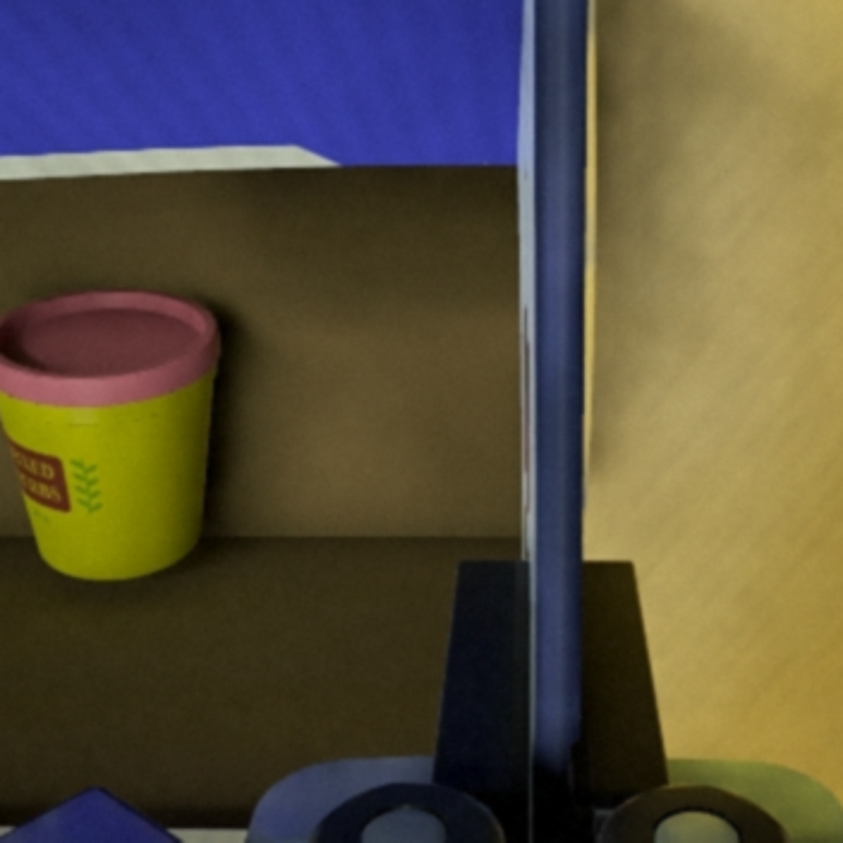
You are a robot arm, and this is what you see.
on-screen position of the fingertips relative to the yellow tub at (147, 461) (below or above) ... Below.
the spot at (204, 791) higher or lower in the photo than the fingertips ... Lower.
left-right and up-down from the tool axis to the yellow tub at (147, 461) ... Left 86 mm; down 42 mm.
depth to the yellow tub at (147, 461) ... 290 mm.
